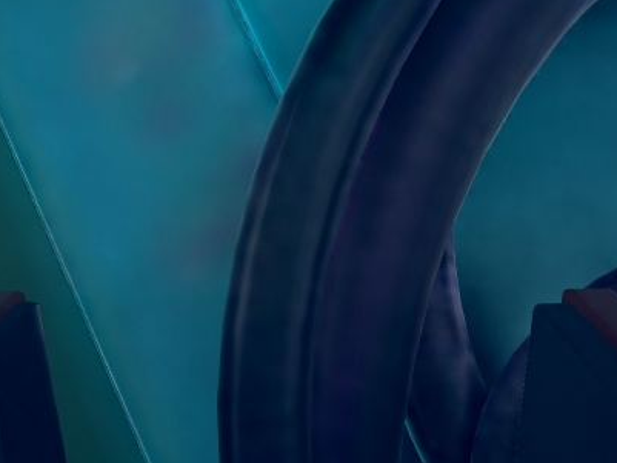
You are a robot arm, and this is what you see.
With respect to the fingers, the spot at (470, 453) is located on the right.
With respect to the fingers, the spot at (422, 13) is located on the right.
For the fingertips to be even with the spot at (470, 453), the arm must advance 1.6 in.
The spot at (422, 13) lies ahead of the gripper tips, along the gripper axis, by 0.4 in.
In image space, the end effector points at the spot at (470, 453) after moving down.
